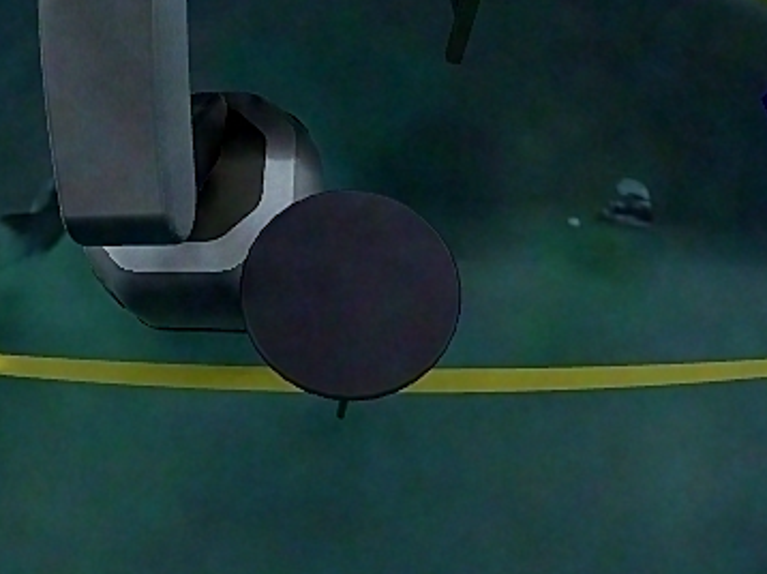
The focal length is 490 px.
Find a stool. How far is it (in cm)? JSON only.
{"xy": [371, 273], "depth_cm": 69.3}
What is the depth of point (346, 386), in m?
0.651
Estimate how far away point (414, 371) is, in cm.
65.3
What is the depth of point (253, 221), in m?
0.908
